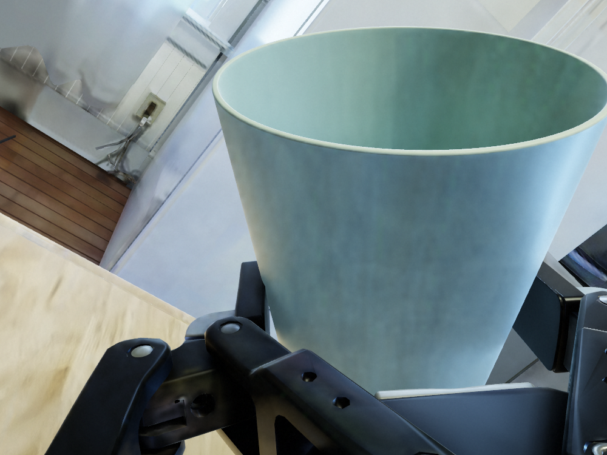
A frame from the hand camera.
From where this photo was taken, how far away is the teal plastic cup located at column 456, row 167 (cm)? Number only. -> 8.8
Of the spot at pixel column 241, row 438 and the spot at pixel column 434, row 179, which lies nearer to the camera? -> spot at pixel column 434, row 179
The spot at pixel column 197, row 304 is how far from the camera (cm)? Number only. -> 141.8
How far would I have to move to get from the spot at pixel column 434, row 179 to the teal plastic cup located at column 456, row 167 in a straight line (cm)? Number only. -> 0.4
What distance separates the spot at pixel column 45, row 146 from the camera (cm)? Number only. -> 190.2
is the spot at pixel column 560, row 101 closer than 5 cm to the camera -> nope
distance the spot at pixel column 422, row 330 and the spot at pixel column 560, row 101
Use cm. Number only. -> 6.9
